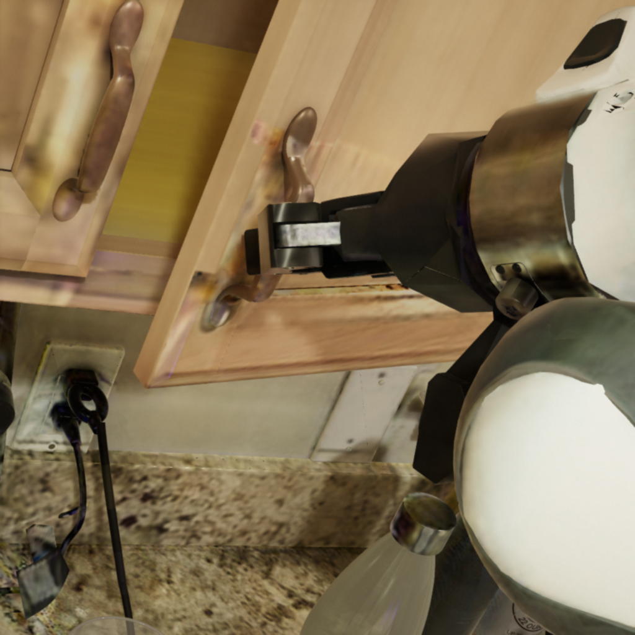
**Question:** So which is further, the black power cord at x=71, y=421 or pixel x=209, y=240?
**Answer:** The farther one is the black power cord at x=71, y=421.

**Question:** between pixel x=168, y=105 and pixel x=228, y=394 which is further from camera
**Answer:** It's pixel x=228, y=394.

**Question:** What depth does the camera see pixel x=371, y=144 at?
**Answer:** Its depth is about 75.4 cm.

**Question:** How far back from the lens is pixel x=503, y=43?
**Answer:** 75.9 cm.

